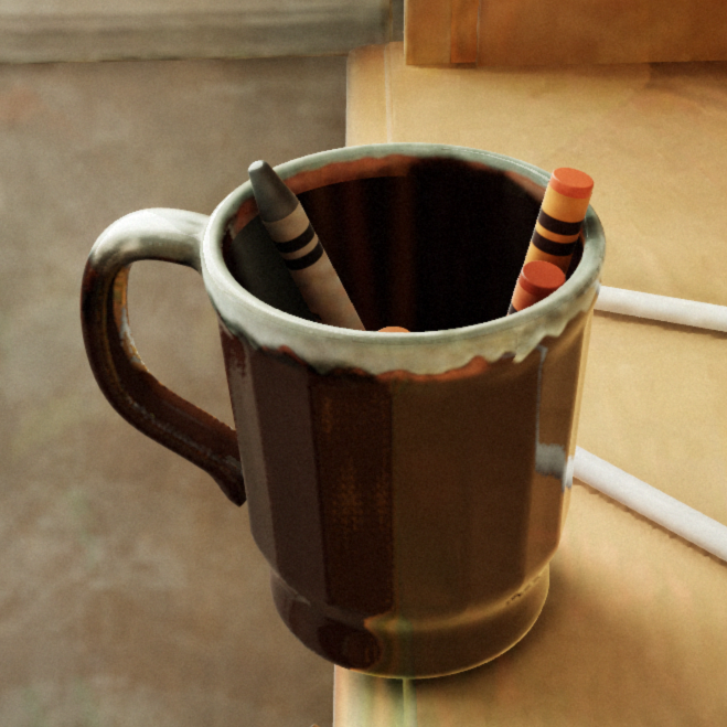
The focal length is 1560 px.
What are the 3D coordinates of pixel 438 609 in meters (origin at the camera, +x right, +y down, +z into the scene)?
(0.014, 0.047, 0.295)

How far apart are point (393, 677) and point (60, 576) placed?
1.699ft

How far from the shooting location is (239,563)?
0.795m

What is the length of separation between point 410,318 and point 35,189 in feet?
1.242

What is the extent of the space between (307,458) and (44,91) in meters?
0.411

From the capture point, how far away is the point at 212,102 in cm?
65.1

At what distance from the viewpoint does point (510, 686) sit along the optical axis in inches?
12.21

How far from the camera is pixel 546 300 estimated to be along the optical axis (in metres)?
0.264

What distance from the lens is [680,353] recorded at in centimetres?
40.7

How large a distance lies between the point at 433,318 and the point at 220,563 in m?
0.483

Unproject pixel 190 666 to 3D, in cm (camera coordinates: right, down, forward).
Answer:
(-9.3, 16.3, 83.6)

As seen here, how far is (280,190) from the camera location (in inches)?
11.70

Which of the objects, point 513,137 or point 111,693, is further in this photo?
point 111,693

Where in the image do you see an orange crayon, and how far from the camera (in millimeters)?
[560, 209], 282 millimeters

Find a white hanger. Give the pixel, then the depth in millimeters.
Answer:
(685, 522), 342 millimeters

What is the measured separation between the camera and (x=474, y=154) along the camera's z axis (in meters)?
0.311

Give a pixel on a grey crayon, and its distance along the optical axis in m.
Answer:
[327, 290], 0.310 m

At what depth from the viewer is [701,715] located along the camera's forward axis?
0.303 meters

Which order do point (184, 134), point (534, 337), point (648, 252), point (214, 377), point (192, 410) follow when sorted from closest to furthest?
point (534, 337) < point (192, 410) < point (648, 252) < point (184, 134) < point (214, 377)

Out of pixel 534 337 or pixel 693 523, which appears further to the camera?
pixel 693 523

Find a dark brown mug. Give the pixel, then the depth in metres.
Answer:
(409, 563), 0.287 metres
